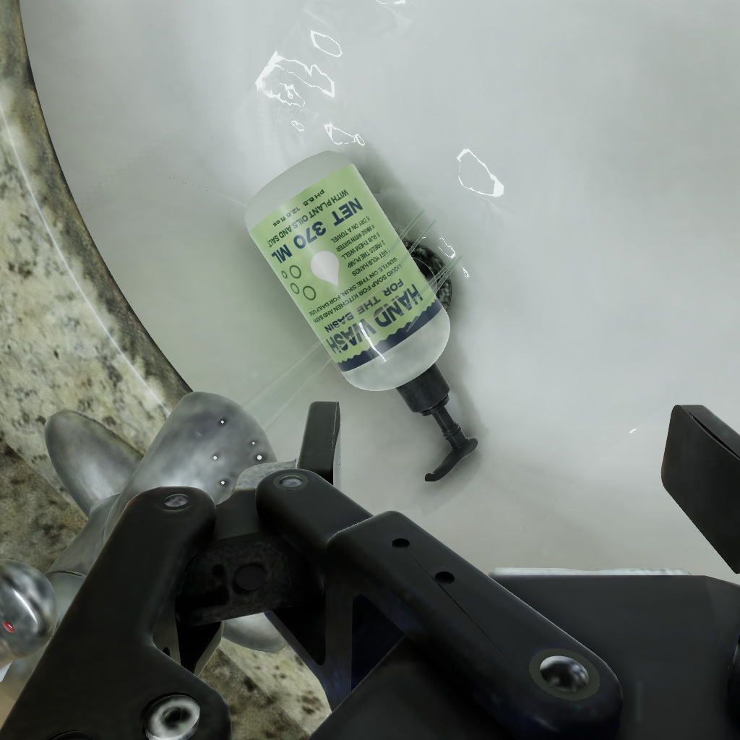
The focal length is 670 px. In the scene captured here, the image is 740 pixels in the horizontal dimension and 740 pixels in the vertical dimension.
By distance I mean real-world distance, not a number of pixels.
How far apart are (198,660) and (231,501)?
26 millimetres

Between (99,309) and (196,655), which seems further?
(99,309)

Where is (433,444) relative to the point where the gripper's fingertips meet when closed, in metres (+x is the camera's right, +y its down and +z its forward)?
(0.006, 0.032, 0.237)

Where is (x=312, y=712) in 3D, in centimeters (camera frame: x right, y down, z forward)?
(-3.0, 18.0, 35.4)

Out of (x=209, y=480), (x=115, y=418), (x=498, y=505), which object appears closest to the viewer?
(x=209, y=480)

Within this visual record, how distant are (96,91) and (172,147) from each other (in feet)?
0.16

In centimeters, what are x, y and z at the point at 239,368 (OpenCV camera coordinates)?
(-7.6, -0.1, 39.1)

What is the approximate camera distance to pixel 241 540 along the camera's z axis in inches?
4.31

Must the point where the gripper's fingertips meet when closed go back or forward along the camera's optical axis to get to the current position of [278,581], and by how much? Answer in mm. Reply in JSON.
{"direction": "back", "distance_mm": 58}

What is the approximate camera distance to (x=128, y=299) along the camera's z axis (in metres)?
0.35

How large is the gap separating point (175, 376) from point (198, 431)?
11.2cm

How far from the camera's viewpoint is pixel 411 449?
0.41 m

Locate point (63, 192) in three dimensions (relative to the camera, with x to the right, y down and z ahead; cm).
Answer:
(-13.5, -7.8, 29.5)

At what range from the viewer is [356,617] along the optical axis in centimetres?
9.4

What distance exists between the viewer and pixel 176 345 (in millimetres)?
367

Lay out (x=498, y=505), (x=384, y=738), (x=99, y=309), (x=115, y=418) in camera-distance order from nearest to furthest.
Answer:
(x=384, y=738) → (x=99, y=309) → (x=115, y=418) → (x=498, y=505)

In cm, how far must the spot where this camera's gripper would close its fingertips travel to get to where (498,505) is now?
21.9

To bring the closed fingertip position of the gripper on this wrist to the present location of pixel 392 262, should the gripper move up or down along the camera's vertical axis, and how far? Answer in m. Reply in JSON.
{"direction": "up", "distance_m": 0.068}

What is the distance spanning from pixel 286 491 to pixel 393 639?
2.9 cm

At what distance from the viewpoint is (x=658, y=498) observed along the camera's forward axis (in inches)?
13.49

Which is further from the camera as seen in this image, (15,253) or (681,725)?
(15,253)

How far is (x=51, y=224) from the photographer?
0.29 meters

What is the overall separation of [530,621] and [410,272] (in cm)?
28.9

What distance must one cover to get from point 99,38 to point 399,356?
21.0 cm

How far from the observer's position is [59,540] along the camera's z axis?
0.35 m

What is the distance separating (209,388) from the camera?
372mm

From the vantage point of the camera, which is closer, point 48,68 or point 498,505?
point 48,68
